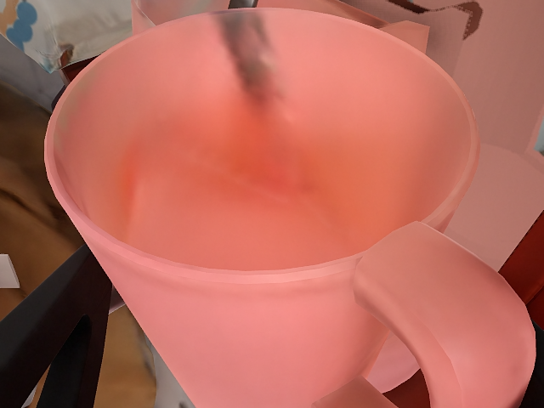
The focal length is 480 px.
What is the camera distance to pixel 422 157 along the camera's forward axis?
111mm

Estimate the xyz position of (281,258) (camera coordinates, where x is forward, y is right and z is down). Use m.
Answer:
(0.180, 0.004, 0.020)

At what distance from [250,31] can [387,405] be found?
0.318ft

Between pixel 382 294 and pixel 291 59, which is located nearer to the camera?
pixel 382 294

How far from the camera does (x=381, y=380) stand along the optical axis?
18.6 cm

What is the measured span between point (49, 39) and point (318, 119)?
0.803ft

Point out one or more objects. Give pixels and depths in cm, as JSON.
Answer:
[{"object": "pink mug", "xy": [199, 153], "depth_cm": 14.2}]

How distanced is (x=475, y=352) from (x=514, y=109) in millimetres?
139

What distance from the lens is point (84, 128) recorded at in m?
0.10

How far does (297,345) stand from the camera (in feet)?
0.28

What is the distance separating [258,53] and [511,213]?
125 mm

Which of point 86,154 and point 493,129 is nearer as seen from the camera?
point 86,154

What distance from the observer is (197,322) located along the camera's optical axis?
0.266 feet

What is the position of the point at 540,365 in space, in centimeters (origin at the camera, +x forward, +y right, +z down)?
(7.0, 3.9, 2.3)

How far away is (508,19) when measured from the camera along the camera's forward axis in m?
0.16

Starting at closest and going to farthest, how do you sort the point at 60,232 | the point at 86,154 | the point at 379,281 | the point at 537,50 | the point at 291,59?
the point at 379,281 → the point at 86,154 → the point at 291,59 → the point at 537,50 → the point at 60,232

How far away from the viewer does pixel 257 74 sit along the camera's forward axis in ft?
0.43

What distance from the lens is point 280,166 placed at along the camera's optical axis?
0.15m
